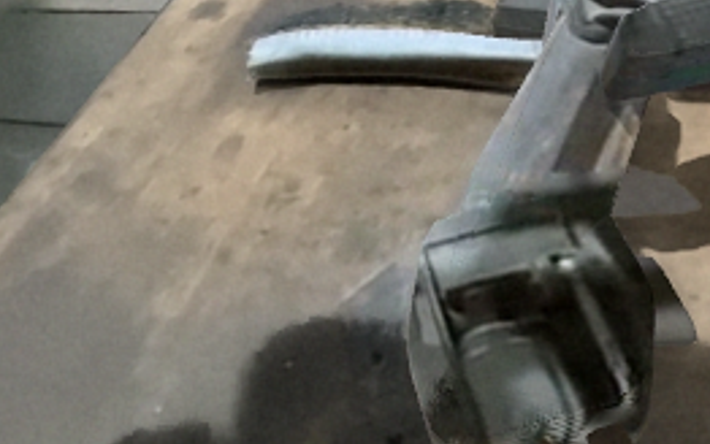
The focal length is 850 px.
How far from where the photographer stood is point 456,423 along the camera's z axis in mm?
277

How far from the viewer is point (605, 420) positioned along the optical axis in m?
0.272

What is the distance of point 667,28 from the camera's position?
0.919 feet

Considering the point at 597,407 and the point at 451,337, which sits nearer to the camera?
the point at 597,407

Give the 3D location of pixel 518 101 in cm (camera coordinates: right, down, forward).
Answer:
(6.0, -4.5, 32.0)

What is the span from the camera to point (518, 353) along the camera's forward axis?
0.282 m

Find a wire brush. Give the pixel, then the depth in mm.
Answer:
(337,44), 439 mm

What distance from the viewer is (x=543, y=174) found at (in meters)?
0.308

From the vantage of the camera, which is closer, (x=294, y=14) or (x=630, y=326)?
(x=630, y=326)

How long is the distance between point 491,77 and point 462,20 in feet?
0.164

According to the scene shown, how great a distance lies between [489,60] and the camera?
0.408m

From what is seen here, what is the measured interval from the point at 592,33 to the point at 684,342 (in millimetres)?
120

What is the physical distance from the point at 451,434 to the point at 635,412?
57 mm

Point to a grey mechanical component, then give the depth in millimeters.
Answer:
[516,323], 289 millimeters

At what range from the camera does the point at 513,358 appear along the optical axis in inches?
11.10

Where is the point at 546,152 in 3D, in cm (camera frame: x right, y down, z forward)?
(6.8, -2.5, 31.2)

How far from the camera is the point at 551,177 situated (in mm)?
307

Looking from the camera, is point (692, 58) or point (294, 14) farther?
point (294, 14)

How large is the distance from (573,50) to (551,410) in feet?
0.464
